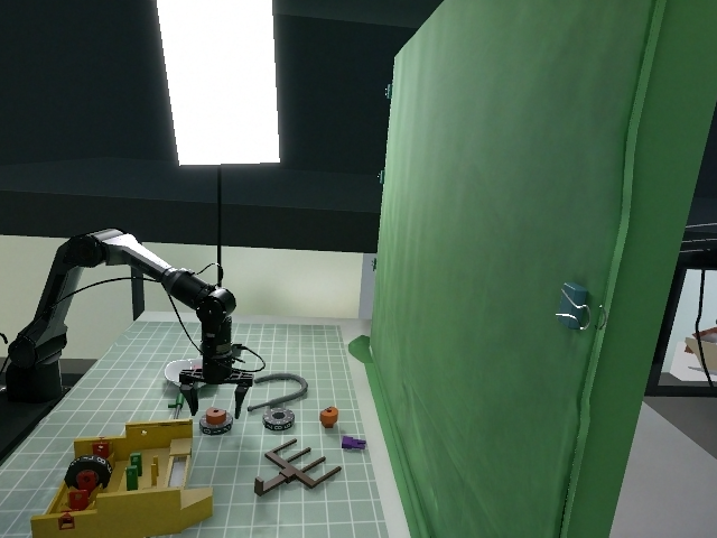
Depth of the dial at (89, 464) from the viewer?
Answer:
Approx. 76.5 cm.
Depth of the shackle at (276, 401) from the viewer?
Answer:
Approx. 108.7 cm.
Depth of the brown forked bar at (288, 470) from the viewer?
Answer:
Approx. 86.1 cm.
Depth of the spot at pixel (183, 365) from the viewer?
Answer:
Approx. 119.8 cm.
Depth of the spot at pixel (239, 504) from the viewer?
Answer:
Approx. 79.1 cm.
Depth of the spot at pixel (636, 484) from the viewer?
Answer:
Approx. 91.3 cm.
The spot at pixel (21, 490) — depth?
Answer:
Approx. 78.9 cm.
